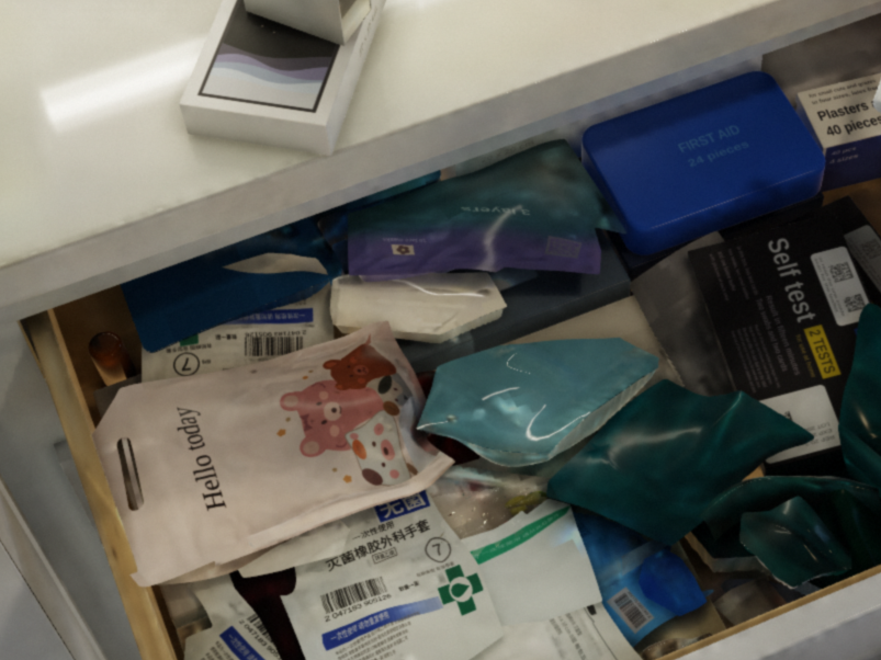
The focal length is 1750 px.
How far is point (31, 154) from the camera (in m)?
1.115
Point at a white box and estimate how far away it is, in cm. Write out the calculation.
Pixel: (257, 90)
Opposite edges: (218, 10), (364, 62)
Span in pixels = sqrt((364 - 218)**2 + (62 - 10)**2) = 155 px
Real span ~ 10.1 cm
Distance from the camera = focal length * real span / span in pixels = 1750 * 10.1 / 155 = 114.0 cm
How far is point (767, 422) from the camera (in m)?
1.112
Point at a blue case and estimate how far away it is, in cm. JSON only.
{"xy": [720, 180], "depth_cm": 125.1}
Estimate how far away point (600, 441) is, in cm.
115.1
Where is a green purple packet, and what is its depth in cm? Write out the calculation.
Pixel: (484, 214)
Opposite edges: (347, 214), (610, 205)
Span in pixels = sqrt((610 - 347)**2 + (214 - 205)**2) = 263 px
Real span ~ 18.7 cm
Distance from the camera = focal length * real span / span in pixels = 1750 * 18.7 / 263 = 124.4 cm
